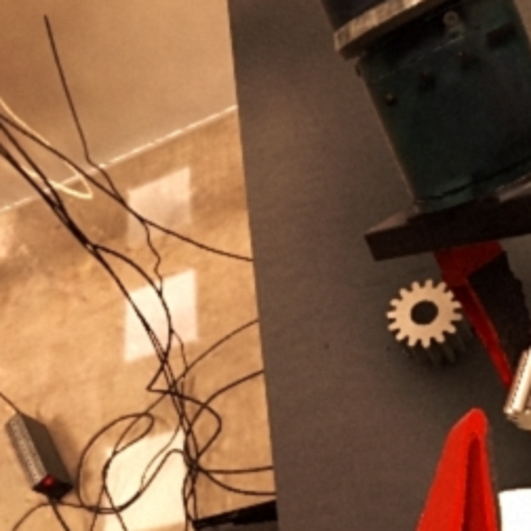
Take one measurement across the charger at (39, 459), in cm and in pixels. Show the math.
Actual size ≈ 22.7 cm
Edge pixels: (18, 413), (58, 501)
Size in the image = sqrt((58 - 18)^2 + (501 - 413)^2) = 97 px
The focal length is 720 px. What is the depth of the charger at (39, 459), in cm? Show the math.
Distance from the camera = focal length * actual size / size in the image = 720 * 22.7 / 97 = 168.5 cm
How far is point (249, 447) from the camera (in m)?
1.464
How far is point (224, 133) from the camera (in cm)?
199.7
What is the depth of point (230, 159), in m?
1.932
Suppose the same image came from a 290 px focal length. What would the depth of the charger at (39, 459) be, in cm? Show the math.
Distance from the camera = focal length * actual size / size in the image = 290 * 22.7 / 97 = 67.9 cm
